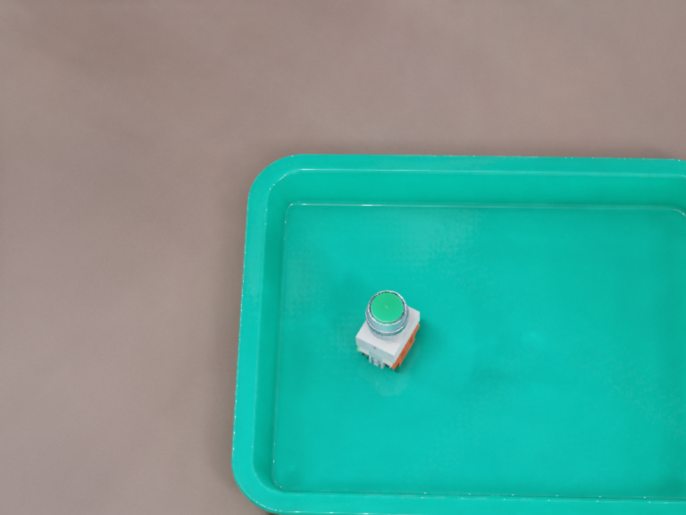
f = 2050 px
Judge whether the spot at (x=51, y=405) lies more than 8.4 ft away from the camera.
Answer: no
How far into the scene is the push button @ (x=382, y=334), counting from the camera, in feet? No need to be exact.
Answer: 4
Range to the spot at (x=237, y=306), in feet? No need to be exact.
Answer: 5
